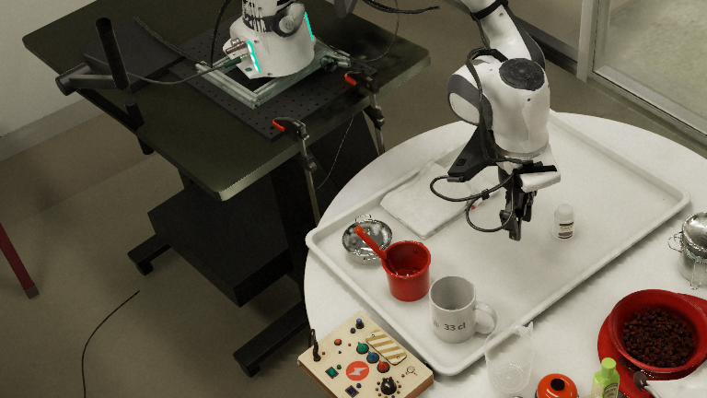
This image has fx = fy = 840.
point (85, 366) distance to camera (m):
2.50
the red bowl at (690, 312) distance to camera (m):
1.43
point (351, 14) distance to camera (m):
2.07
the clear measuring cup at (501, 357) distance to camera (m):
1.45
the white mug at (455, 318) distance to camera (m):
1.44
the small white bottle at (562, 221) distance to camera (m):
1.61
